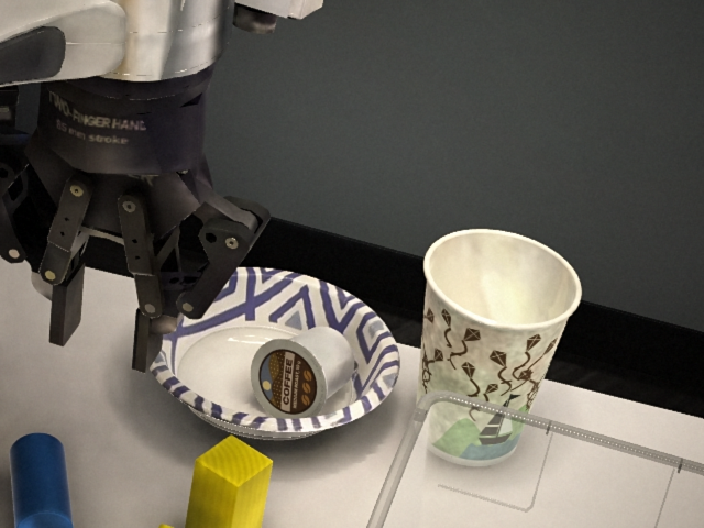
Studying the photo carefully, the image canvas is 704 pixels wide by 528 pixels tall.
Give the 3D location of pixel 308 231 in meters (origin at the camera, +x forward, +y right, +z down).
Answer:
(2.429, -0.052, -0.039)

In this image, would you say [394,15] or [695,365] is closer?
[394,15]

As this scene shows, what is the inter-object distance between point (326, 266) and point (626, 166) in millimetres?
396

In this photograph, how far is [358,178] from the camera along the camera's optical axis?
2378 millimetres

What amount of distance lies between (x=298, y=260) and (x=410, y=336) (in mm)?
168

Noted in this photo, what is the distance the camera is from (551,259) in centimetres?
114.2

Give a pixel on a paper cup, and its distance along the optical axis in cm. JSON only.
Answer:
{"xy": [491, 286], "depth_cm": 116.6}

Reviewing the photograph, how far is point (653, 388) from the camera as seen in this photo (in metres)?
2.403

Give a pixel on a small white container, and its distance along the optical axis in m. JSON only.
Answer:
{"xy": [285, 370], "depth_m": 1.147}

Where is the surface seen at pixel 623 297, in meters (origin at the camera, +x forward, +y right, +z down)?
(2.380, 0.319, 0.039)

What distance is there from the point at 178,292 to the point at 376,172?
1.454 meters

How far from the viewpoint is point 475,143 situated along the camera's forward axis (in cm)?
231.5

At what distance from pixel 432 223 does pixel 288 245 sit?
0.602ft

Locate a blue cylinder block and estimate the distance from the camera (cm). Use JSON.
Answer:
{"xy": [40, 487], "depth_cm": 104.4}

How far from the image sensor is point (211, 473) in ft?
3.379

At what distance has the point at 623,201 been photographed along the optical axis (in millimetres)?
2310

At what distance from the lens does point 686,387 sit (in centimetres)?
241.5

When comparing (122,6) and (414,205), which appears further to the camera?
(414,205)

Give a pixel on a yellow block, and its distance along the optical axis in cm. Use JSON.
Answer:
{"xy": [223, 477], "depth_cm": 102.6}

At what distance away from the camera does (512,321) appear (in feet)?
3.846

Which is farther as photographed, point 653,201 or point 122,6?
point 653,201
